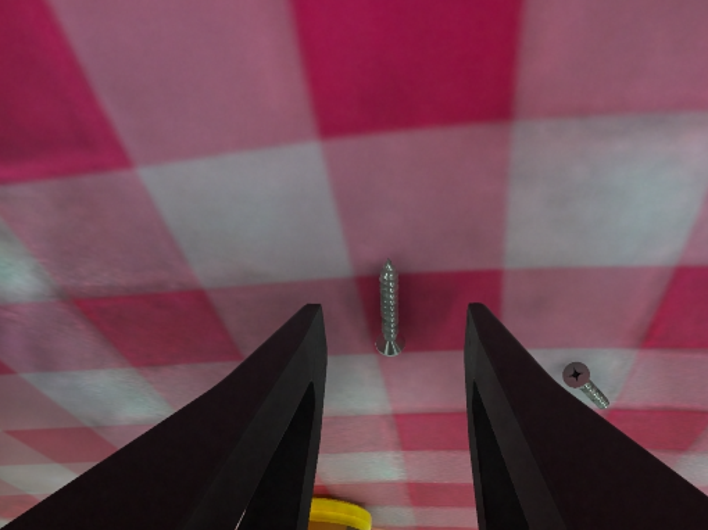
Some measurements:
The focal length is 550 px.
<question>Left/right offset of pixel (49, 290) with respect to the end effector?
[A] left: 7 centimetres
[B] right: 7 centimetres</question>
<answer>[A] left: 7 centimetres</answer>
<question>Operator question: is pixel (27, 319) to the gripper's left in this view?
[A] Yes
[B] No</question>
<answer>[A] Yes</answer>
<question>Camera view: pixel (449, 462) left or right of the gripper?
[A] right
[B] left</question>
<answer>[A] right</answer>
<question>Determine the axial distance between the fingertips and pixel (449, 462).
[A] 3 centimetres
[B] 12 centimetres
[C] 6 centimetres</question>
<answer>[A] 3 centimetres</answer>
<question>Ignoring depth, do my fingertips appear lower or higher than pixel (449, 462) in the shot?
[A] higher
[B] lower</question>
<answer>[A] higher</answer>
